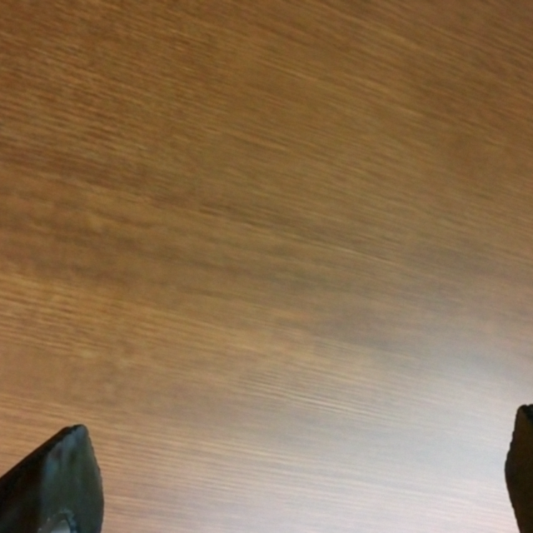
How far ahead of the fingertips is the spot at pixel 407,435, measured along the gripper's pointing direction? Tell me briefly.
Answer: 123mm forward.
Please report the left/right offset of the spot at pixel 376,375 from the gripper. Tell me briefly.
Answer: 38mm to the right, approximately.
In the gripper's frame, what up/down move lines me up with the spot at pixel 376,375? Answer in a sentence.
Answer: Move the gripper 90mm down.
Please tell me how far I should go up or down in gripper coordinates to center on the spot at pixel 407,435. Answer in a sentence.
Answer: The gripper should go 121mm down.
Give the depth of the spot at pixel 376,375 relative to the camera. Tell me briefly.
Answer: 252mm from the camera.
